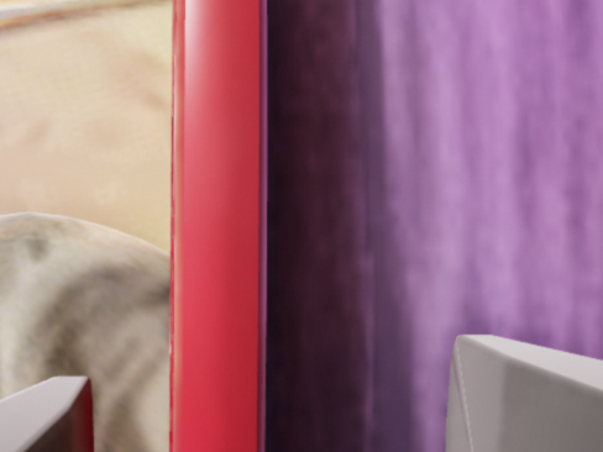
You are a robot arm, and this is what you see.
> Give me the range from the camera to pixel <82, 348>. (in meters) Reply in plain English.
Pixel <82, 348> appears at a camera distance of 0.270 m.
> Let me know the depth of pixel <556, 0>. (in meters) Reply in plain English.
Looking through the camera, pixel <556, 0> is about 0.111 m away.
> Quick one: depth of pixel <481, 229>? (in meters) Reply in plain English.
The estimated depth of pixel <481, 229> from the camera is 0.106 m.
